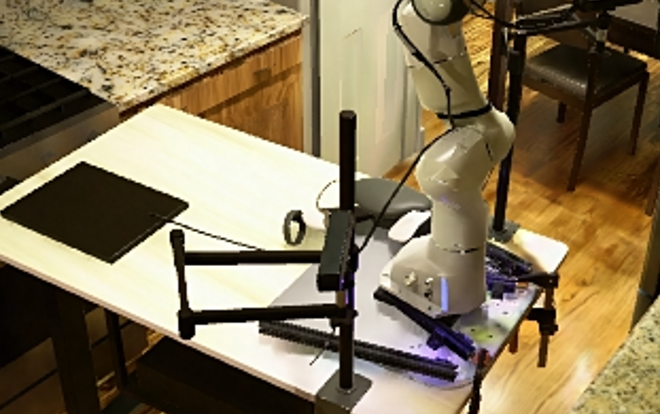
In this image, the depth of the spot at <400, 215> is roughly 2.16 meters.
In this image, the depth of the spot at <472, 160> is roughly 1.71 meters.
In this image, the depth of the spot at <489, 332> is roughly 1.94 meters.
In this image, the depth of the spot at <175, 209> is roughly 2.28 meters.
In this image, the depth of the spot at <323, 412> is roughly 1.83 meters.
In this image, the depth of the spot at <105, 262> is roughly 2.15 meters.
